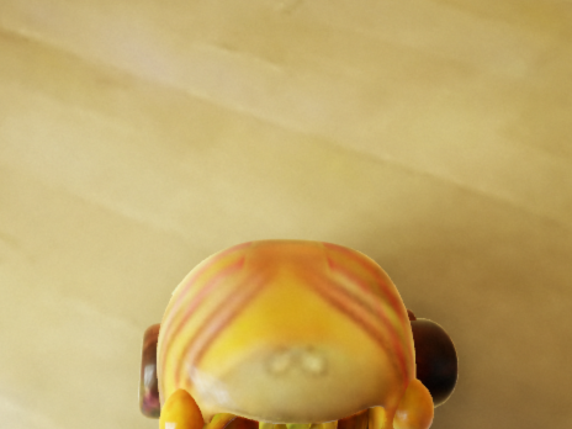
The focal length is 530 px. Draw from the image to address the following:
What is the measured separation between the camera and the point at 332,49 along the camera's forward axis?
10.51 inches

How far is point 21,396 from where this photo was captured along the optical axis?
218 mm

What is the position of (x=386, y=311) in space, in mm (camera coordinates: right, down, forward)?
(29, 28, 153)

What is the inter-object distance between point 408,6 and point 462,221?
0.387 feet

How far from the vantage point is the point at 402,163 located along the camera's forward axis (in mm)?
245

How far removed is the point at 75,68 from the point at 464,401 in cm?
24.0

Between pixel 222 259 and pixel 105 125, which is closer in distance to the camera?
pixel 222 259

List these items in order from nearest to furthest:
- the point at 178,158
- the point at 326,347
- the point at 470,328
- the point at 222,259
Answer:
the point at 326,347, the point at 222,259, the point at 470,328, the point at 178,158

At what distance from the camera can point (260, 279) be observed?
0.154m

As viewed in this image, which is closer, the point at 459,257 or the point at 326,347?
the point at 326,347

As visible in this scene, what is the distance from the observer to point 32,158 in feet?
0.834

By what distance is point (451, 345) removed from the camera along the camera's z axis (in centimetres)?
17.2

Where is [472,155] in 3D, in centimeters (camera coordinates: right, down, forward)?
(8.5, -2.7, 24.4)

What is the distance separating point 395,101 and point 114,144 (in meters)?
0.138

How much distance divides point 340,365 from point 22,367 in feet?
0.499

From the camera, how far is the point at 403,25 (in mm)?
270

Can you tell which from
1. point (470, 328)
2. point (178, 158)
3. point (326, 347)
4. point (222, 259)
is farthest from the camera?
point (178, 158)

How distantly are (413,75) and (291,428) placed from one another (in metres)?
0.181

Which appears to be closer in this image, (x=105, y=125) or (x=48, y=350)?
(x=48, y=350)

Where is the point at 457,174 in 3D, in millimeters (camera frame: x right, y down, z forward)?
(78, -18, 242)

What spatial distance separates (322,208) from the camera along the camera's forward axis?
239 millimetres

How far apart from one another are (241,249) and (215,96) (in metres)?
0.120

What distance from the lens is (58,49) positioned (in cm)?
27.5
